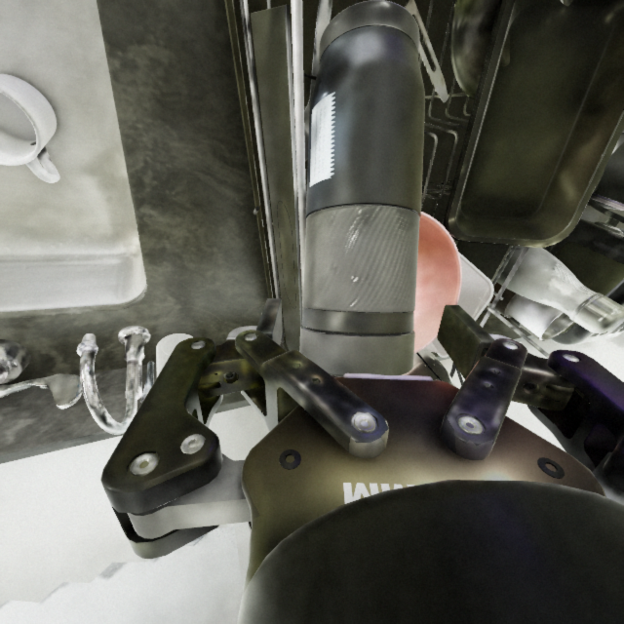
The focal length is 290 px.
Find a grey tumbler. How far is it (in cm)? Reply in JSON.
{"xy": [382, 54], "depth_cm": 15.3}
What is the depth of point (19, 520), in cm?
29.7
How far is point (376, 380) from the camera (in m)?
0.09
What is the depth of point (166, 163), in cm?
29.0
